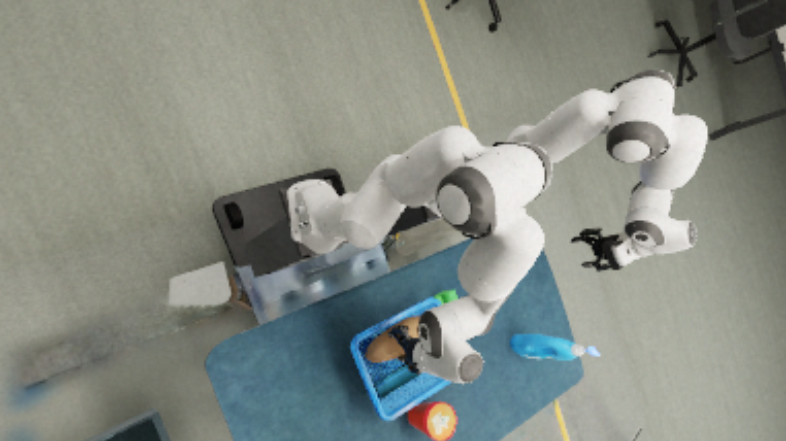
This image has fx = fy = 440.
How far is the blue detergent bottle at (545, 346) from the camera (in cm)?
146.9
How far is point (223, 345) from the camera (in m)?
1.169
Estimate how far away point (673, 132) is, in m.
0.938
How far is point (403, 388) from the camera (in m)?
1.376
